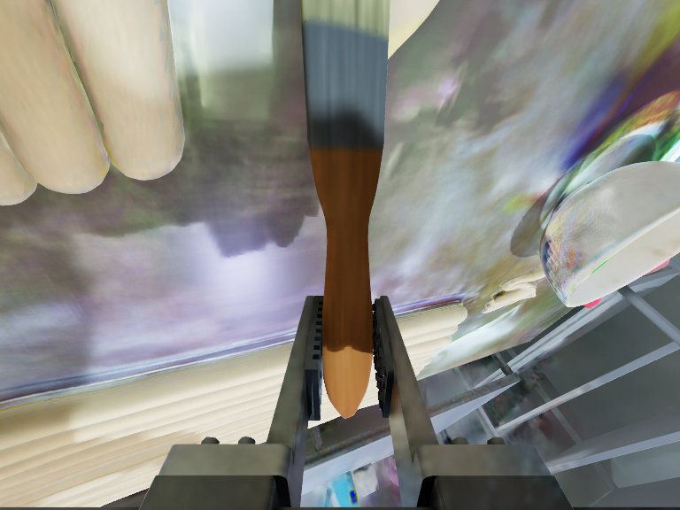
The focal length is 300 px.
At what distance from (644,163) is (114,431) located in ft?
1.641

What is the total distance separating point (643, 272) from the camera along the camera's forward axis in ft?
1.042

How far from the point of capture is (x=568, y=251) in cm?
25.8

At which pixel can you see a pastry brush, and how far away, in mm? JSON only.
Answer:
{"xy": [350, 88], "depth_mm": 94}

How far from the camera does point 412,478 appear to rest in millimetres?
68

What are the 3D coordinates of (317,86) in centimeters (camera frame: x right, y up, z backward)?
(-0.7, 5.0, -9.0)

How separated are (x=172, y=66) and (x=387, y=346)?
0.113 meters

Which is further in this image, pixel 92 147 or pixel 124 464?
pixel 124 464

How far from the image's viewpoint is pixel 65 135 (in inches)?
3.76

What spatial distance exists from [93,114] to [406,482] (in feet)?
0.478

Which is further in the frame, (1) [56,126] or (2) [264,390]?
(2) [264,390]

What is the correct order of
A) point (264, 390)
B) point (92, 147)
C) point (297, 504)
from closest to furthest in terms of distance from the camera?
point (297, 504) < point (92, 147) < point (264, 390)

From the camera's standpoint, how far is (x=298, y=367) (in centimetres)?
9.1

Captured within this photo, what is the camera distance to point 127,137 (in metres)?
0.101

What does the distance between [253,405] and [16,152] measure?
0.317 m

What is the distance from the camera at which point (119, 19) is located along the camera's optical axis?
0.262 ft

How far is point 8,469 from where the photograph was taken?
24.3 centimetres

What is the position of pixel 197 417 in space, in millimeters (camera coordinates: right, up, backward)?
(-147, -168, -315)
